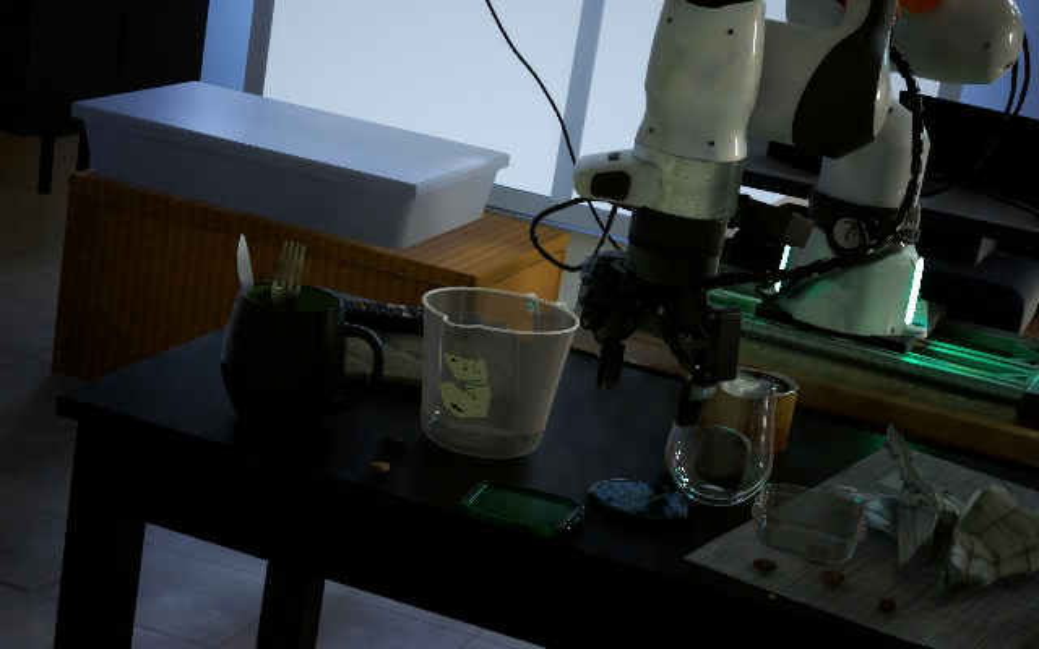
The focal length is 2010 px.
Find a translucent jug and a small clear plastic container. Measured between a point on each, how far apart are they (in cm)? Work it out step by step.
Translucent jug: pixel (468, 385), depth: about 168.0 cm
Small clear plastic container: pixel (784, 526), depth: about 159.2 cm
Gap in the image plane: about 27.5 cm
Depth gap = 168.0 - 159.2 = 8.8 cm
Straight-line distance = sqrt(gap in the image plane^2 + depth gap^2) = sqrt(27.5^2 + 8.8^2) = 28.9 cm
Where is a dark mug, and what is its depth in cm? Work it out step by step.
Location: (293, 356)
Opposite edges: (222, 349), (384, 366)
Span in the image = sqrt((384 - 222)^2 + (366 - 349)^2) = 163 px
Real span: about 13.8 cm
Distance from the camera = focal length * real span / span in the image = 2010 * 13.8 / 163 = 170.2 cm
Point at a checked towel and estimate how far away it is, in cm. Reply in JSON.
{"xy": [984, 523], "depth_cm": 164.2}
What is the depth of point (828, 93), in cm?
156.5
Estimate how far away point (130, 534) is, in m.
1.743
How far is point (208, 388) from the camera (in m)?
1.776
